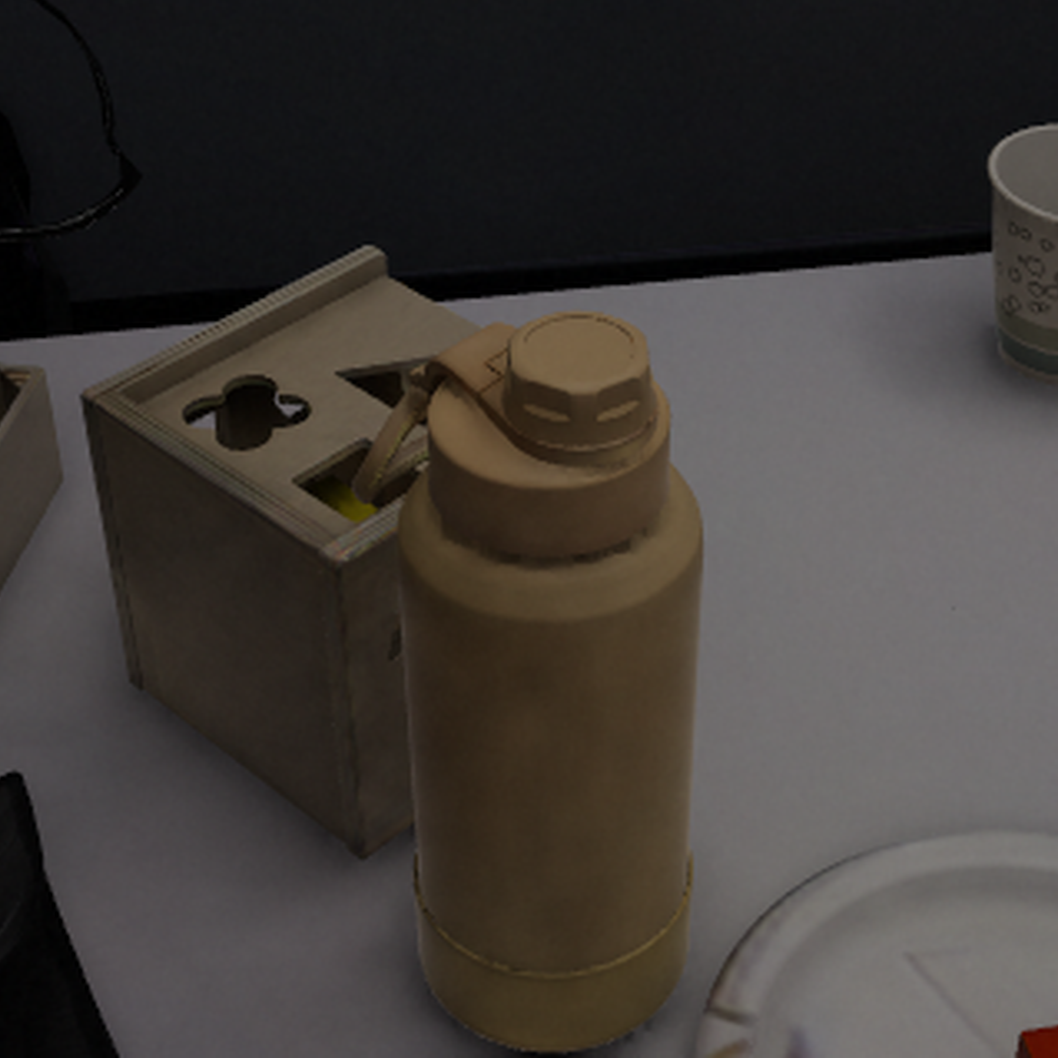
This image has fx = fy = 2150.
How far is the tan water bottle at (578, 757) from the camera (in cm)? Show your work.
Physical size ≈ 8.6 cm
Edges: (411, 760), (692, 756)
Size in pixels = √((692 − 411)² + (760 − 756)²) = 281 px
Distance from the camera = focal length × physical size ÷ size in pixels = 2150 × 8.6 ÷ 281 = 65.8 cm
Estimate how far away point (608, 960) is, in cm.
68.5
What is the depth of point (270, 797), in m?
0.800
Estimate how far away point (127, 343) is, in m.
1.036
